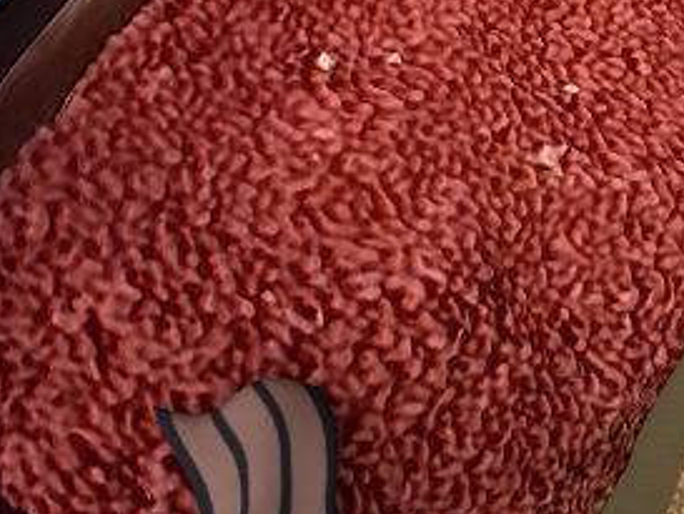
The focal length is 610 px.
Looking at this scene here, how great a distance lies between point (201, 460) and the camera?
247mm

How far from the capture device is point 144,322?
273mm

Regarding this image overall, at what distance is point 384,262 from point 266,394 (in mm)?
92

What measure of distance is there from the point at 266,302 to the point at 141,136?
106mm

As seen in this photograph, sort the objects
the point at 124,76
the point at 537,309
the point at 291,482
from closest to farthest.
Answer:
the point at 291,482 < the point at 124,76 < the point at 537,309

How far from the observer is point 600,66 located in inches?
13.87

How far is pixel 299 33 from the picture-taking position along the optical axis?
329 mm

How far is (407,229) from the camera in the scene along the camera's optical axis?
30.7cm

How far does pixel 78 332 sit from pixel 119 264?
0.04m

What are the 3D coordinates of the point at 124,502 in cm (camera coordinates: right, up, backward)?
(-10.3, -11.3, -25.5)

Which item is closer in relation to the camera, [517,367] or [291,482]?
[291,482]

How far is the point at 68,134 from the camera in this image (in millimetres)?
284

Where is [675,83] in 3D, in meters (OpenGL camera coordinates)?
(0.217, 0.113, -0.343)

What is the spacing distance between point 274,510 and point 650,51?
0.36m

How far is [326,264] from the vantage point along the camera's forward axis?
1.012ft

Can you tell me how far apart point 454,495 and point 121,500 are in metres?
0.16

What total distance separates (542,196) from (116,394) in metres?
0.25

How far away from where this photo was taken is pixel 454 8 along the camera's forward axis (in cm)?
34.7

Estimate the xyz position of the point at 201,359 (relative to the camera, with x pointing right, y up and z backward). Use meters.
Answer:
(-0.066, -0.048, -0.278)

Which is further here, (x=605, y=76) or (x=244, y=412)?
(x=605, y=76)

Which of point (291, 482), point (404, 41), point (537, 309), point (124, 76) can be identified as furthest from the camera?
point (404, 41)

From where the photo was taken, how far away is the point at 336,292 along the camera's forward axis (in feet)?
0.98

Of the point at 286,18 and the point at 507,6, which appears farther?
the point at 507,6
